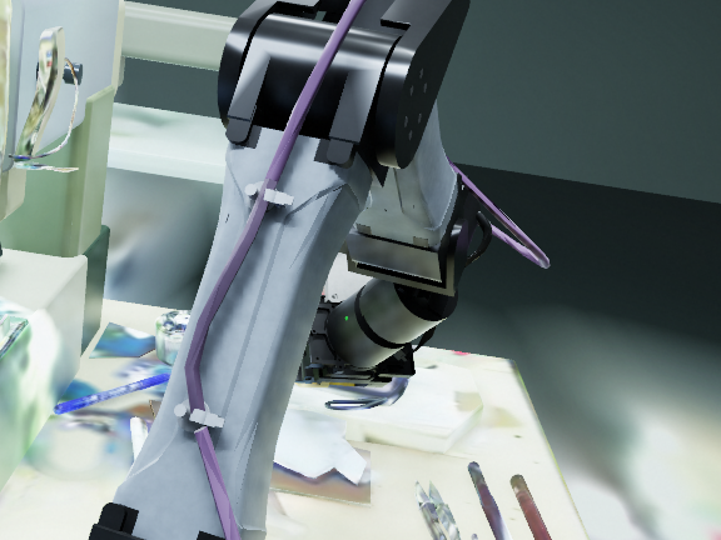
**Question:** The blue scrap seen at column 134, row 346 closer than 70 centimetres to the lens? Return a boolean.
**Answer:** False

**Question:** Could you estimate how far the white paper seen at column 311, row 435 is from the camera? Report lengths in centimeters. A rough figure will do. Digits only.
**Answer:** 97

**Question:** I'd like the distance from the camera to the white slab seen at column 444, row 419. Report lengths in centimeters. A rough figure will do. Digits only.
**Answer:** 105

